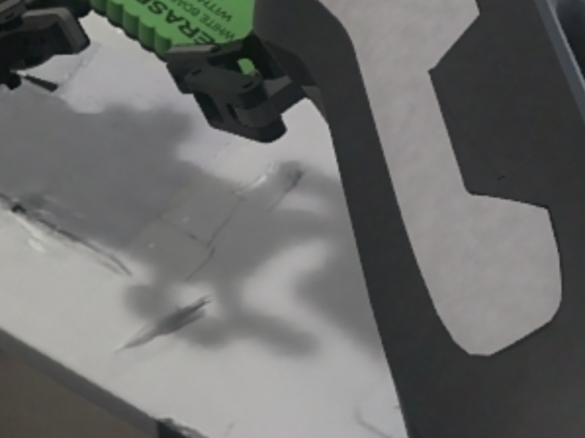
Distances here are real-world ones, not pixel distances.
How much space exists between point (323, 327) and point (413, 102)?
2.042 feet

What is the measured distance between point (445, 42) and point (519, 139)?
0.147 feet

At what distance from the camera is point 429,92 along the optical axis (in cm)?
38.4

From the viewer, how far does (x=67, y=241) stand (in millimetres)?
1044

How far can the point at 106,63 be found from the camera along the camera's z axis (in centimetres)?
114.5

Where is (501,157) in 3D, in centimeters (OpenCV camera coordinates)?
(4.6, -1.4, 35.7)

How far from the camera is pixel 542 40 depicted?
38.1cm

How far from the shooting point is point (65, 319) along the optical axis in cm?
100.5

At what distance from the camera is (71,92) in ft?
3.70

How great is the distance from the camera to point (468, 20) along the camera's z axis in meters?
0.40

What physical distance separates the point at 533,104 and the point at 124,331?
0.66 m

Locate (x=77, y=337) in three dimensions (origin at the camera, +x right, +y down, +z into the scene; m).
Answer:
(-0.131, 0.072, 0.997)

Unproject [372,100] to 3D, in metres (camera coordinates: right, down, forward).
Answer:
(0.019, -0.029, 0.396)

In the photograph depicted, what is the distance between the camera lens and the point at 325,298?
39.92 inches

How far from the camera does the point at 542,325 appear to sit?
323mm
